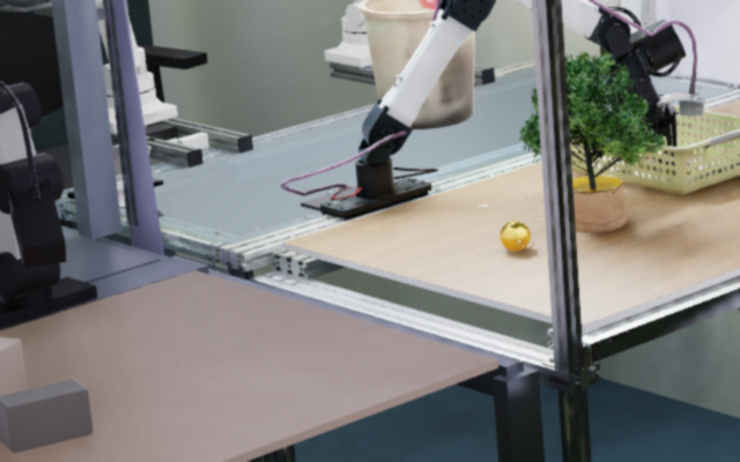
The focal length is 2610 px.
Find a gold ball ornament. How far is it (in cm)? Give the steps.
Position in the image: (512, 229)
Edge pixels: (499, 235), (530, 235)
Span in the image = 530 - 499 = 31 px
Physical span ~ 4.9 cm
Distance from the camera = focal length * physical span / span in the image = 2610 * 4.9 / 31 = 412.5 cm
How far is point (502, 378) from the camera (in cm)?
361.8
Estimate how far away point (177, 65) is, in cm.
600.0
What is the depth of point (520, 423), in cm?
363.1
